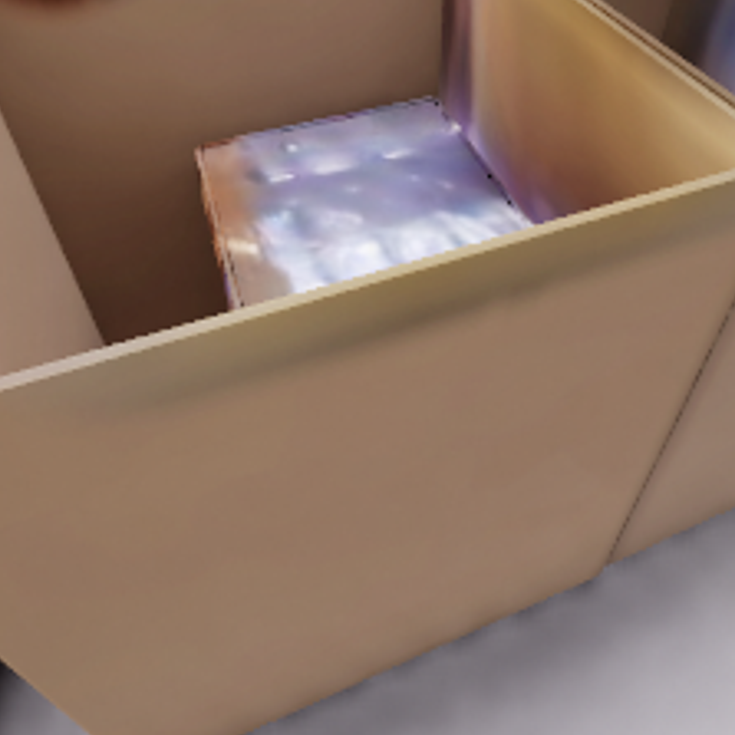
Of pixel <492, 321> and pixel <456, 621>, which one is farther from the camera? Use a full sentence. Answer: From the camera's viewpoint, the farther of pixel <456, 621> and pixel <492, 321> is pixel <456, 621>.
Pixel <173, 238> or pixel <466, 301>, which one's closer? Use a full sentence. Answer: Checking pixel <466, 301> against pixel <173, 238>, the one with less depth is pixel <466, 301>.
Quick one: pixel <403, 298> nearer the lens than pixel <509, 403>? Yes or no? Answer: yes
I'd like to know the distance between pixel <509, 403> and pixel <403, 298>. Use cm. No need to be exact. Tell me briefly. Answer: The straight-line distance between pixel <509, 403> and pixel <403, 298> is 16 centimeters.
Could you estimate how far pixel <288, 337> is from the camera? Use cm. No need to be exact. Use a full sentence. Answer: The distance between the camera and pixel <288, 337> comes out to 34 centimeters.
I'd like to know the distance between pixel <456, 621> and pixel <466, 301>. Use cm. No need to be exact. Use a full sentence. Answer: The actual distance between pixel <456, 621> and pixel <466, 301> is close to 52 centimeters.
